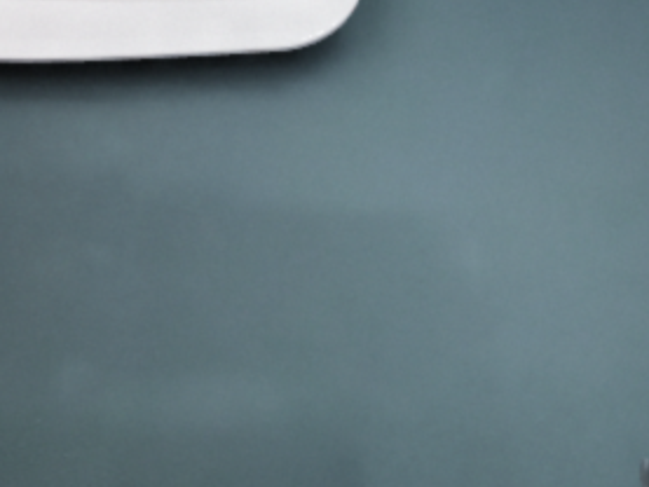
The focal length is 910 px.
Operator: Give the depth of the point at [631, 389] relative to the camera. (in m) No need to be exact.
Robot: 0.17
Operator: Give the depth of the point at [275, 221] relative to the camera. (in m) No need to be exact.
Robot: 0.17
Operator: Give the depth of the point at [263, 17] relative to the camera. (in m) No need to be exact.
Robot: 0.18
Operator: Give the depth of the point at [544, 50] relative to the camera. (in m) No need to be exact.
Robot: 0.19
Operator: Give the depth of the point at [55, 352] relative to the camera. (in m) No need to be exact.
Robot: 0.16
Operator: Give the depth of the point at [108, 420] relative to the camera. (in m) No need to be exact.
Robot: 0.16
